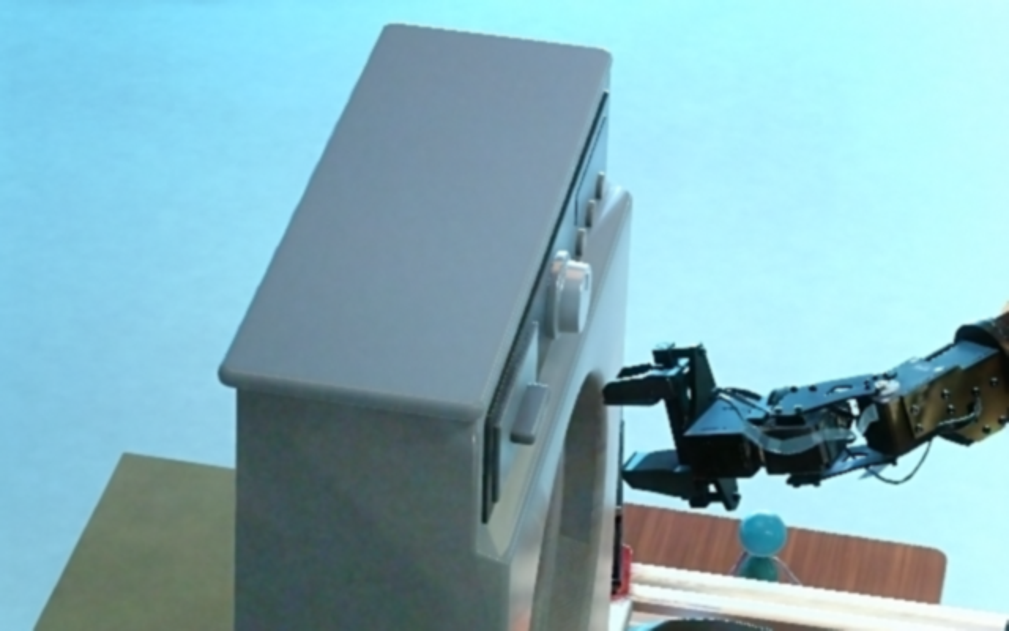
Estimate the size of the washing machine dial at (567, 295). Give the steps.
Actual span: about 4.0 cm
Edge pixels: (563, 332), (572, 261)
Span in the image = sqrt((572 - 563)^2 + (332 - 261)^2) = 72 px
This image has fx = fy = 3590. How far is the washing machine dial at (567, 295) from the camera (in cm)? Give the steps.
Depth = focal length * actual span / span in the image = 3590 * 4.0 / 72 = 199.4 cm
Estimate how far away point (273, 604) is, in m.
1.943
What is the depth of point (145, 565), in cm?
274.8
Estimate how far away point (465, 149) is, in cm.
204.9
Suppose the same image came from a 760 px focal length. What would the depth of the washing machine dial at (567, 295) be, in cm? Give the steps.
Depth = focal length * actual span / span in the image = 760 * 4.0 / 72 = 42.2 cm
